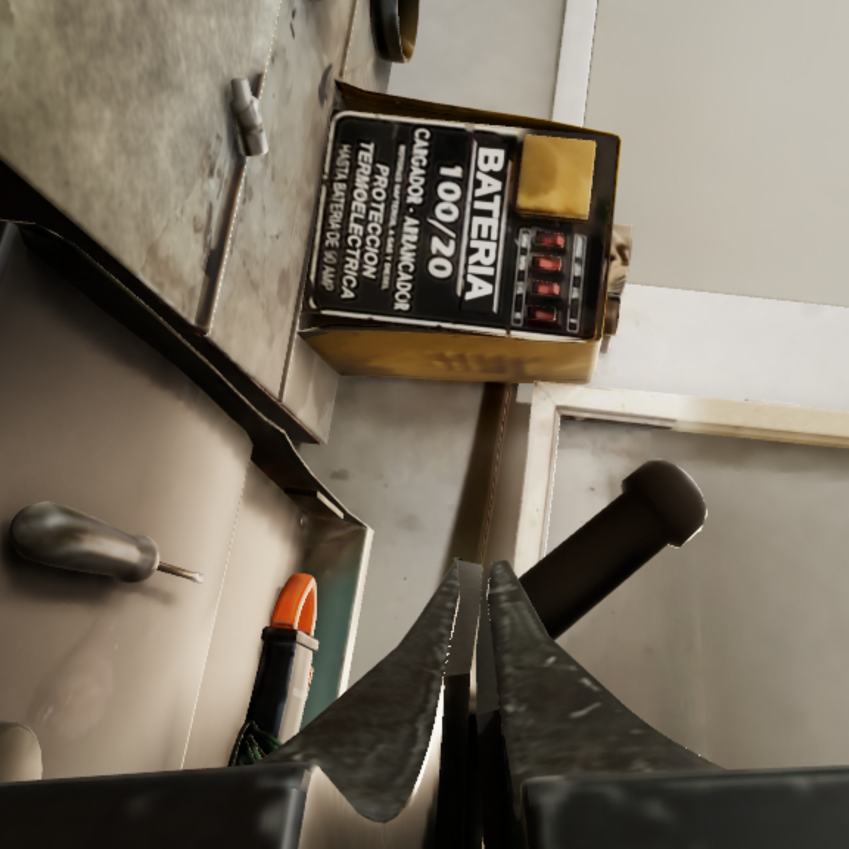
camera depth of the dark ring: 90.7 cm
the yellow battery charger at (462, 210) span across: 26.8 cm
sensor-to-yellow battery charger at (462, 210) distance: 77.2 cm
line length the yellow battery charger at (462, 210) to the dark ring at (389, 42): 26.6 cm
